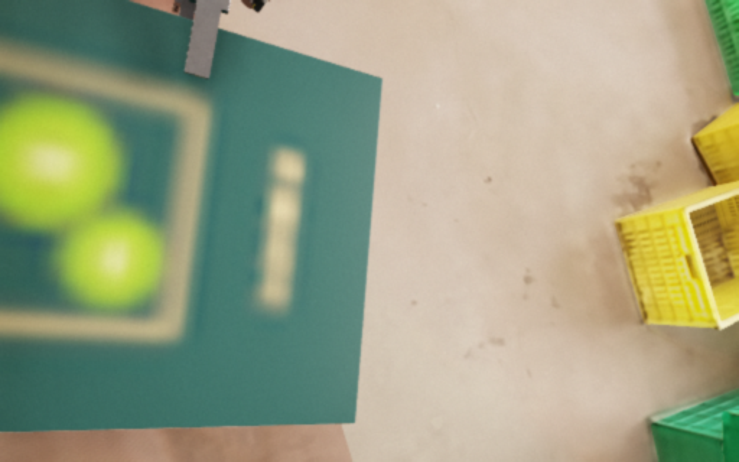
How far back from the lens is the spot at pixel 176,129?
0.39 m
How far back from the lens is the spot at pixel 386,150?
1.46 m
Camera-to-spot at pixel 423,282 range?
1.45 m
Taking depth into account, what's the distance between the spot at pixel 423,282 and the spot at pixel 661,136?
1.05 m
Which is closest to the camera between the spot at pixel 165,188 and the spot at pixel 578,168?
the spot at pixel 165,188
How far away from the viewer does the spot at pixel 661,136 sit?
1.84 m
